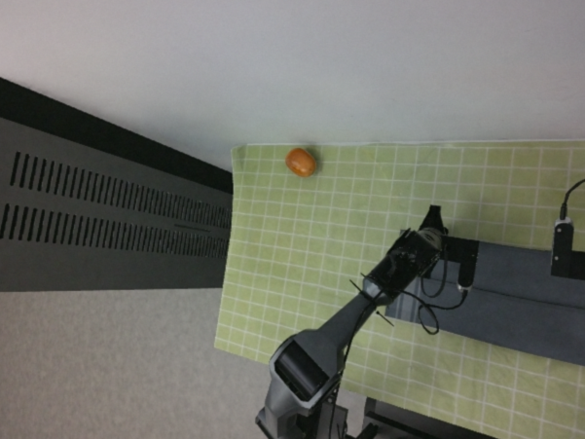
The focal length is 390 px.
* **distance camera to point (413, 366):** 828 mm
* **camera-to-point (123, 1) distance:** 507 mm
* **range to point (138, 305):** 2272 mm
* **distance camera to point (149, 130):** 1136 mm
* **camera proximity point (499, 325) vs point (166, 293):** point (499, 325)
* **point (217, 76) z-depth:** 697 mm
